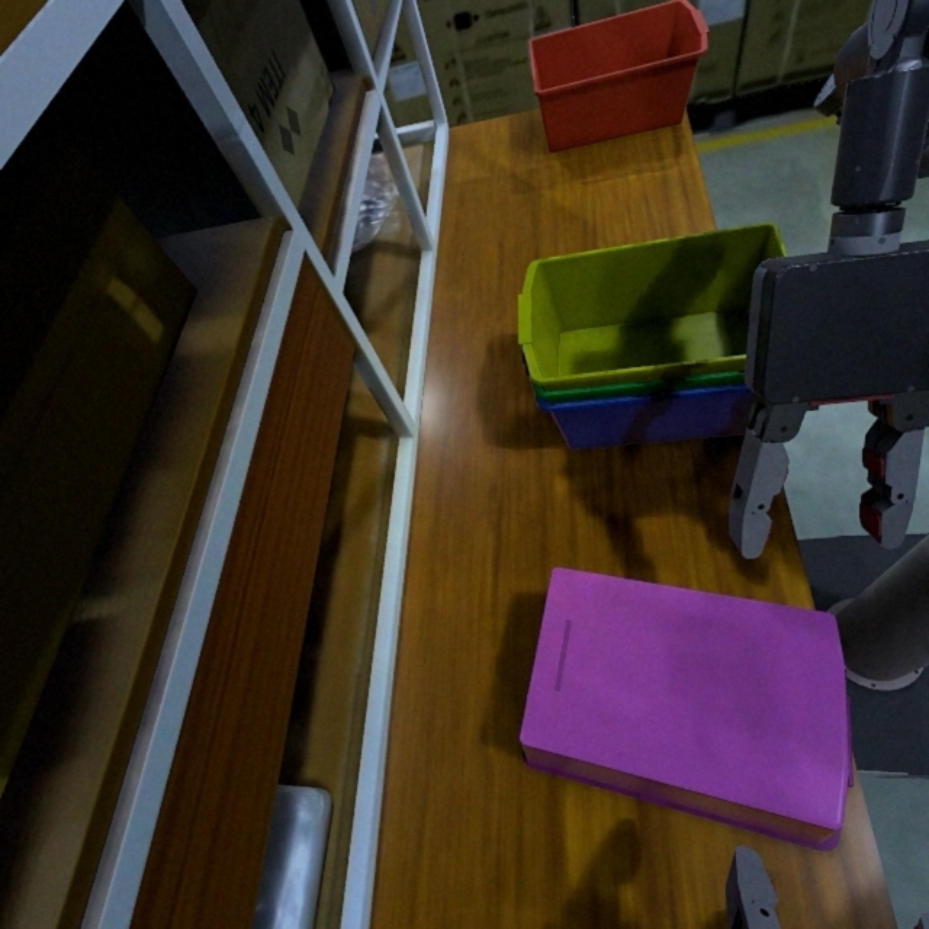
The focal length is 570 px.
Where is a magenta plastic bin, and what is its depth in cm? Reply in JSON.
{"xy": [780, 755], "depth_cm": 50.9}
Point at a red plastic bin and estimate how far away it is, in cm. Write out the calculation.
Pixel: (636, 79)
Opposite edges: (537, 96), (702, 55)
Apparent size = √((702 - 537)² + (96 - 55)²) = 170 px
Physical size ≈ 30.9 cm
Depth = focal length · physical size / apparent size = 570 · 30.9 / 170 = 103.6 cm
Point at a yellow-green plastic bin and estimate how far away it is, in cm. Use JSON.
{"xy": [569, 333], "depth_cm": 90.8}
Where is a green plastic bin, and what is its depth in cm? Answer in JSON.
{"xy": [719, 379], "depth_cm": 68.6}
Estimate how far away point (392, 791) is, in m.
0.70
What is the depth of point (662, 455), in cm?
83.2
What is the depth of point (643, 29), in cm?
121.2
